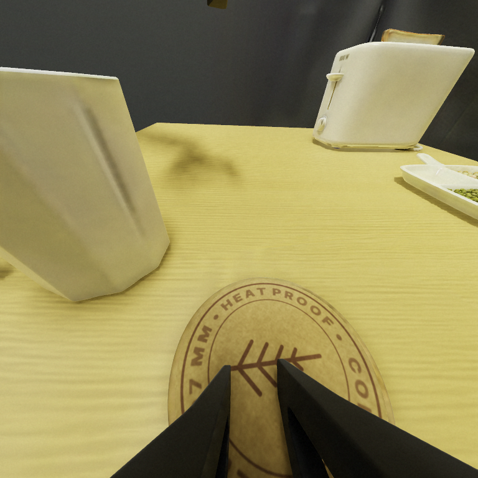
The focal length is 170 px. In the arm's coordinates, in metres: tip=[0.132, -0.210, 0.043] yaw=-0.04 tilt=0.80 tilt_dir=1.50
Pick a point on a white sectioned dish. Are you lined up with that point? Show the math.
White sectioned dish: pixel (434, 180)
Going straight down, the gripper lands at: (252, 380)
Gap right in the picture: about 0.301 m
Gap up in the picture: about 0.243 m
Picture right, in the arm's axes = (cos(yaw), sin(yaw)) = (cos(-0.04), sin(-0.04)) = (0.999, -0.040)
Picture up, in the arm's axes = (-sin(yaw), cos(yaw)) = (0.040, 0.999)
Move = gap right * picture right + gap up * picture up = 0.301 * (0.999, -0.040) + 0.243 * (0.040, 0.999) = (0.310, 0.231) m
Target = tip + move = (0.132, -0.210) + (0.310, 0.231) = (0.442, 0.021) m
Length of the move = sqrt(0.310^2 + 0.231^2) = 0.387 m
Lined up (within 0.02 m)? 0.387 >= 0.02, so no
